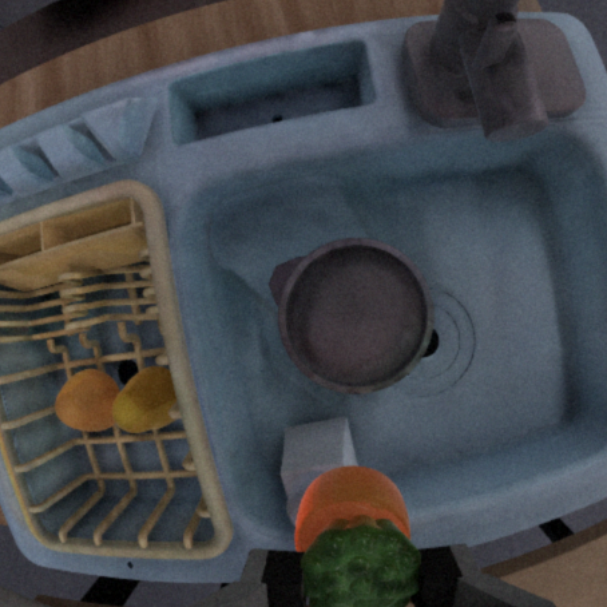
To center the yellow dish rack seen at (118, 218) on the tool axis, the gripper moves 120 mm to the left and 114 mm up.
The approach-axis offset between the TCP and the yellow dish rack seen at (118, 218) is 99 mm.
